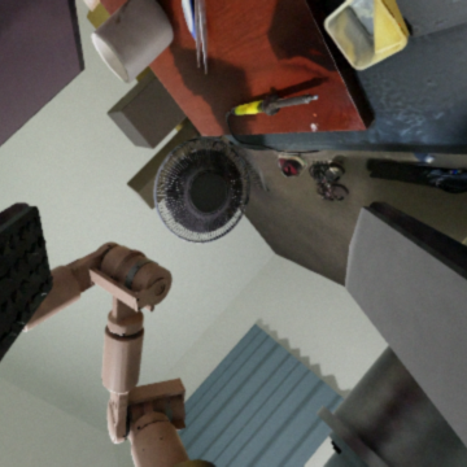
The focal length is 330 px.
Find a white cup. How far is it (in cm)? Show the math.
Location: (142, 25)
Edge pixels: (105, 63), (162, 9)
Size in the image = sqrt((162 - 105)^2 + (63 - 9)^2) = 79 px
True size: about 12.0 cm
Depth = focal length * true size / size in the image = 330 * 12.0 / 79 = 50.1 cm
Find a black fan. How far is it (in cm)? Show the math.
Location: (204, 188)
Edge pixels: (196, 137), (207, 242)
Size in the image = sqrt((207 - 196)^2 + (242 - 137)^2) = 106 px
True size: about 37.4 cm
Depth = focal length * true size / size in the image = 330 * 37.4 / 106 = 116.4 cm
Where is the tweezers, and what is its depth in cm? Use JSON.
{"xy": [203, 33], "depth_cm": 43.2}
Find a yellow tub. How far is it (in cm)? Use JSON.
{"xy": [376, 26], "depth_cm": 26.7}
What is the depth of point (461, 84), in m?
0.272
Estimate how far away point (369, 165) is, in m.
1.587
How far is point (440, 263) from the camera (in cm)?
5.7
